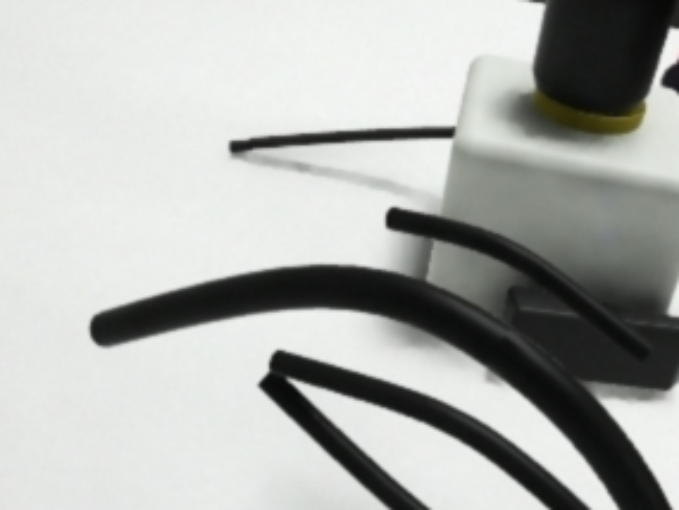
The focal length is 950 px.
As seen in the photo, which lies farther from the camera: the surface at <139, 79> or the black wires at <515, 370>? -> surface at <139, 79>
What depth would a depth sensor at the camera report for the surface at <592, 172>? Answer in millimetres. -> 293
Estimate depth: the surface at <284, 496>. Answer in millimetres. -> 266
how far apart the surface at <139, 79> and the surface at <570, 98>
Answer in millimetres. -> 246
